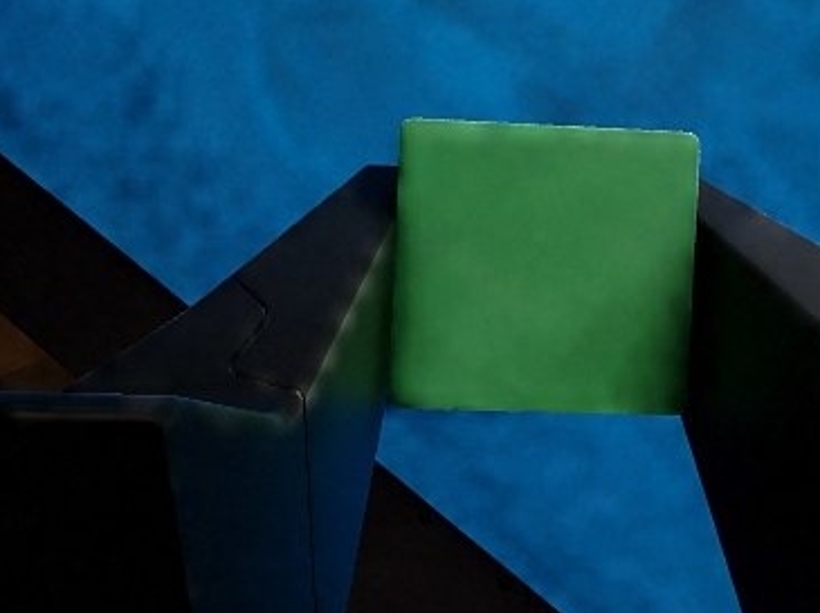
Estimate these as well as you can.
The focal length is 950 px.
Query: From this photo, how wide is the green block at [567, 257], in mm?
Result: Looks like 29 mm.
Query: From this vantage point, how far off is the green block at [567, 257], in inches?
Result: Estimated at 3.6 in.
